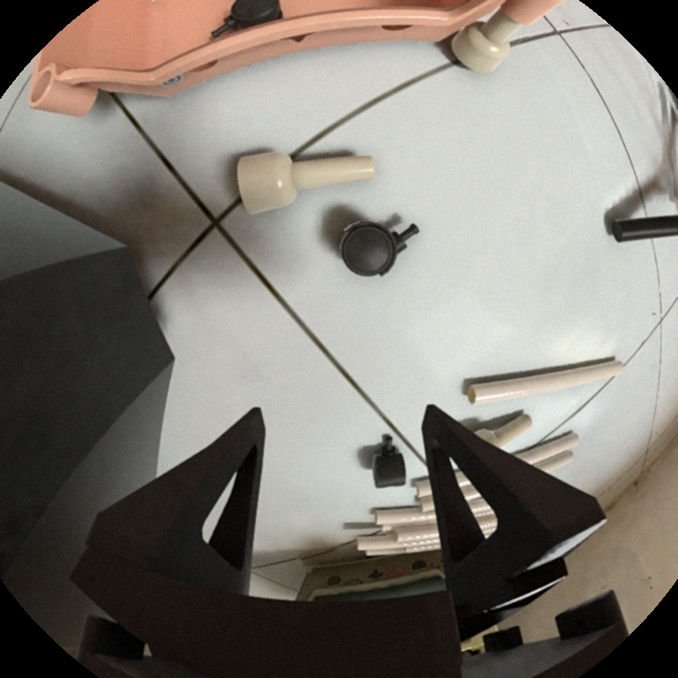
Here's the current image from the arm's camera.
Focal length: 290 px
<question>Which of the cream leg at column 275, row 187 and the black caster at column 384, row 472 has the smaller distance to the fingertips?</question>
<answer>The cream leg</answer>
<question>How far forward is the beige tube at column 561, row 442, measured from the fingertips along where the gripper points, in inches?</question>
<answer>3.5 in</answer>
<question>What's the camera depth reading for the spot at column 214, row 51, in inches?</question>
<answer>3.5 in</answer>
